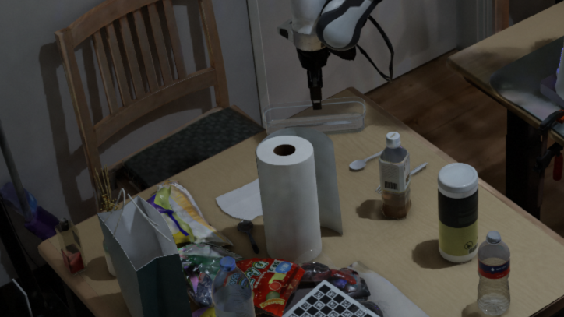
What's the camera depth reading for the white paper towel roll at x=290, y=184?

3.0 meters.

The spot at pixel x=491, y=51 — depth?

3.6 meters.

Based on this photo, what's the distance between the white paper towel roll at x=290, y=184 and the clear tall bottle at x=237, y=309?

0.3 meters.

The clear tall bottle at x=237, y=309 and the spot at pixel x=210, y=39: which is further from the camera?

The spot at pixel x=210, y=39.

depth of the paper shopping bag at x=128, y=226

3.0 meters.

Which of the spot at pixel x=544, y=16 and the spot at pixel x=401, y=275 is at the front, depth-wise?

The spot at pixel x=401, y=275.

